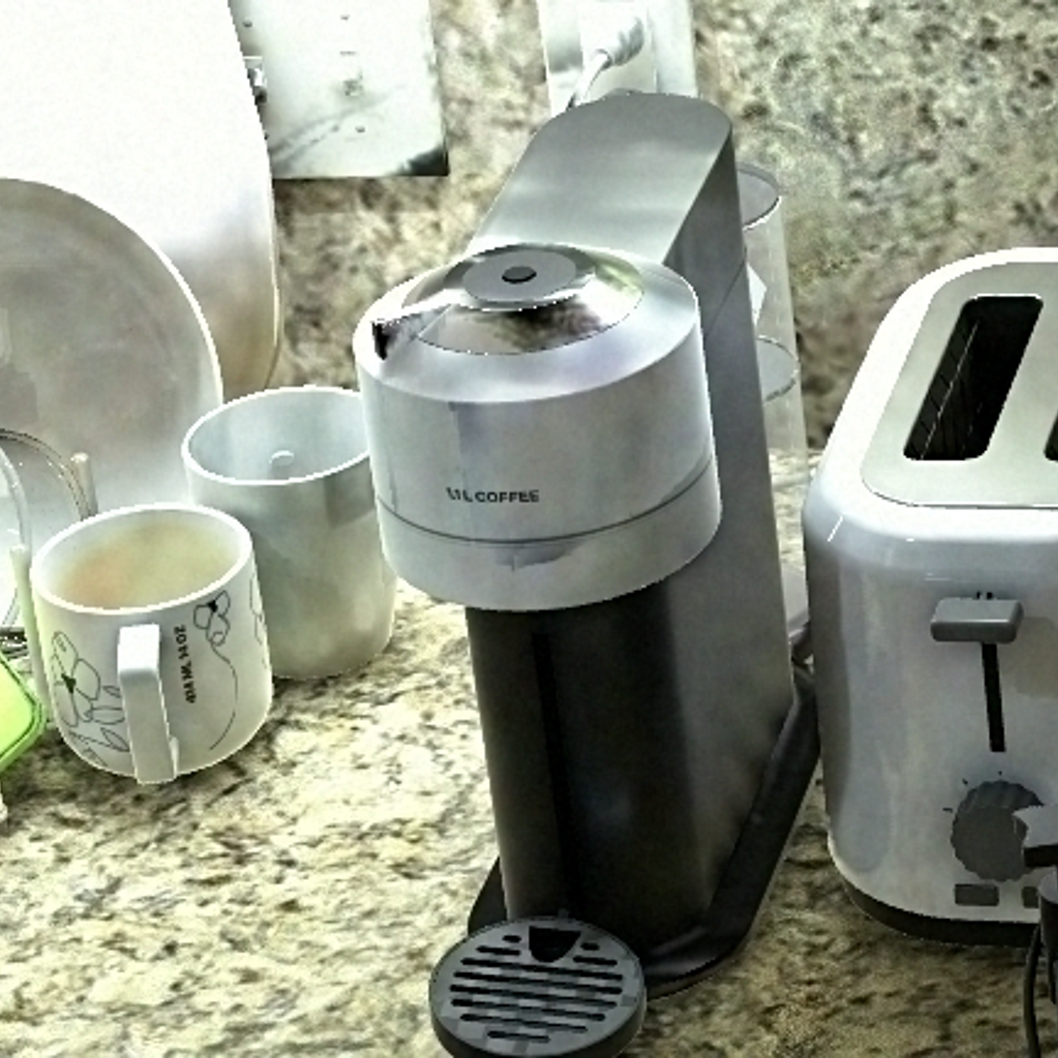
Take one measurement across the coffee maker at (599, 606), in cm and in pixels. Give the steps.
True span ≈ 35.9 cm
Opposite edges: (526, 144), (661, 998)
Span in the image = √((661 - 526)² + (998 - 144)²) = 865 px
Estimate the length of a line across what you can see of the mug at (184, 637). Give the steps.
True span ≈ 9.9 cm
Opposite edges: (44, 661), (264, 624)
Span in the image = √((264 - 44)² + (661 - 624)²) = 223 px
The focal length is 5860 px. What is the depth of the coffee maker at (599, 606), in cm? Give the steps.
Distance from the camera = focal length · true span / span in the image = 5860 · 35.9 / 865 = 243.2 cm
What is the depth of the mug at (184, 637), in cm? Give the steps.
Distance from the camera = focal length · true span / span in the image = 5860 · 9.9 / 223 = 260.2 cm
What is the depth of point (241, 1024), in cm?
243.8
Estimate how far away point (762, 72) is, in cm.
273.3
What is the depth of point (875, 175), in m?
2.743
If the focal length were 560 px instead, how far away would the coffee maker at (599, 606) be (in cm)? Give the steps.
Distance from the camera = focal length · true span / span in the image = 560 · 35.9 / 865 = 23.2 cm
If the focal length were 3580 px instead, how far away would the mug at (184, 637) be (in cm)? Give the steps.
Distance from the camera = focal length · true span / span in the image = 3580 · 9.9 / 223 = 158.9 cm
